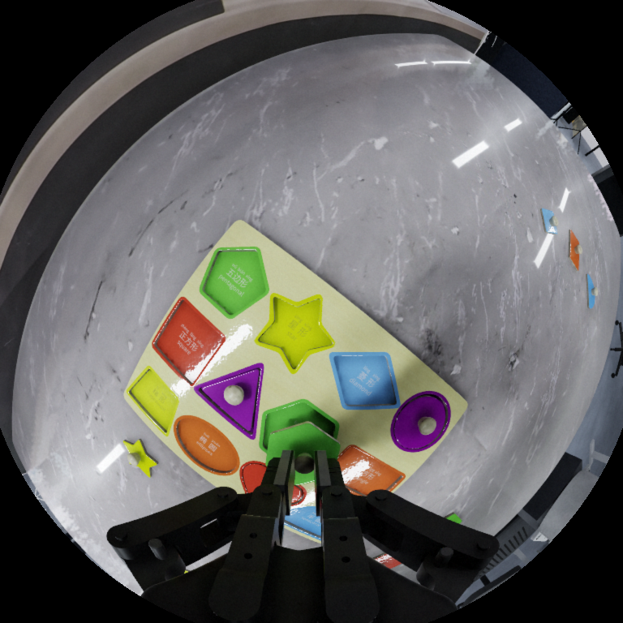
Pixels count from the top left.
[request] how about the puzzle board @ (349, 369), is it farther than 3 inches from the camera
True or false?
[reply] true
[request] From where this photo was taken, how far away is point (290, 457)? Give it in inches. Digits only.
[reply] 4.2
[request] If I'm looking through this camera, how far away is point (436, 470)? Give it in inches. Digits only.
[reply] 5.5
